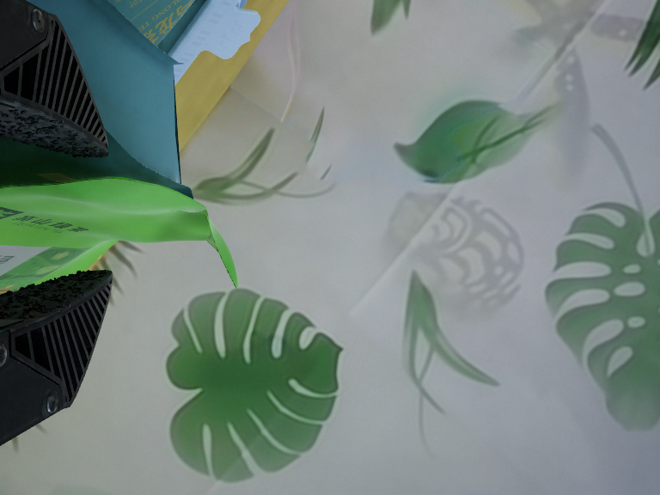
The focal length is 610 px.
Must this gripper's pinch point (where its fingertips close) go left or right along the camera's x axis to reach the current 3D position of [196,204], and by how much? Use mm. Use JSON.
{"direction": "right", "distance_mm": 30}

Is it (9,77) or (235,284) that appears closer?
(9,77)

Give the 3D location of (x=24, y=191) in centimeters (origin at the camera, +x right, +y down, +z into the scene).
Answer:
(-9.1, -1.7, 18.2)

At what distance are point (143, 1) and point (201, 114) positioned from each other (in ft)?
0.699

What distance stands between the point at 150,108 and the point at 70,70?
0.109m

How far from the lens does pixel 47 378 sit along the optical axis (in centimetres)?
14.8

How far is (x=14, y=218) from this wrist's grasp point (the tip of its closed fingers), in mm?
45

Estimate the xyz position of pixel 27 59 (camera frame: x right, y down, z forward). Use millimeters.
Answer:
(-69, -43, 139)

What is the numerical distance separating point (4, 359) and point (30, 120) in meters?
0.060

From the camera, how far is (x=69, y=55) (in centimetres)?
16.1

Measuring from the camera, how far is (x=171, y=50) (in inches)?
15.59

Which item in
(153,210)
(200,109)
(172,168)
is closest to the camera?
(153,210)

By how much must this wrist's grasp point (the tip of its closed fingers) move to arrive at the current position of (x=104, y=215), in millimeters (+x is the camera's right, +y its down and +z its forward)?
(-10, -1, 35)

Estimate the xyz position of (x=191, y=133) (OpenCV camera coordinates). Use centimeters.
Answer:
(-11.9, -9.7, 52.3)

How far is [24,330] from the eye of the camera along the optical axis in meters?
0.137

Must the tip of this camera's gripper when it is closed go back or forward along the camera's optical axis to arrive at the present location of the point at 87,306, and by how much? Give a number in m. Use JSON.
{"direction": "back", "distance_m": 0.030}

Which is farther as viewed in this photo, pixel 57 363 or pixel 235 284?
pixel 235 284

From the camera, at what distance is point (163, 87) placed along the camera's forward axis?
0.281 meters

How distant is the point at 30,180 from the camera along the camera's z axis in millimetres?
249

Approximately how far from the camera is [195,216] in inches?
10.35

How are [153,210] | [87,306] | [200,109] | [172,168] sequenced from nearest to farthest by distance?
[87,306] → [153,210] → [172,168] → [200,109]

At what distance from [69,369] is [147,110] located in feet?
0.458

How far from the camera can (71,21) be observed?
8.57 inches

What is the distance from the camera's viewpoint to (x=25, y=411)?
0.138 meters

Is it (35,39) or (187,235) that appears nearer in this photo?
(35,39)

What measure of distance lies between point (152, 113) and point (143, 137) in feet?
0.058
